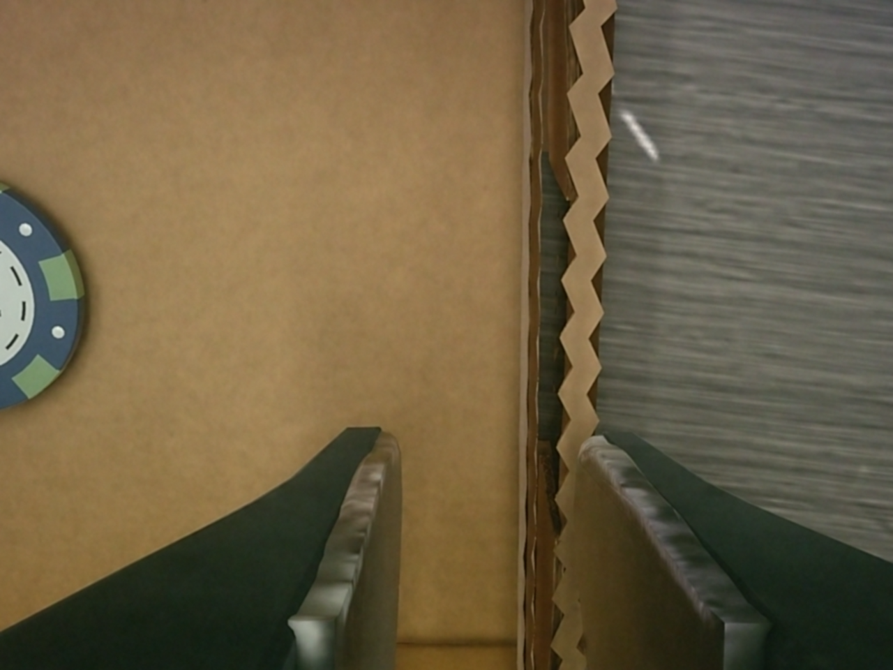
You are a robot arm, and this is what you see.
Q1. Horizontal and vertical move so the jaws point at the surface at 651,343?
(1) 0.03 metres right and 0.02 metres up (2) 0.03 metres left and 0.02 metres up
A1. 1

Q2. What side-to-side motion aligns the claw with the surface at 163,334?
(1) 0.05 metres left (2) 0.05 metres right
A2. 1

Q3. How far does the hand have to reach forward to get level with the surface at 651,343?
(1) 0.05 metres (2) 0.08 metres
A3. 1

Q4. How much space is there between your fingertips and the surface at 516,473?
(1) 0.05 metres (2) 0.25 metres (3) 0.12 metres (4) 0.03 metres
A4. 1

Q5. How far to go forward till I'm level with the surface at 163,334?
(1) 0.08 metres (2) 0.05 metres
A5. 2

Q6. Per the end effector's camera, does it need to go up or down to point at the surface at 163,334?
(1) up (2) down
A6. 1

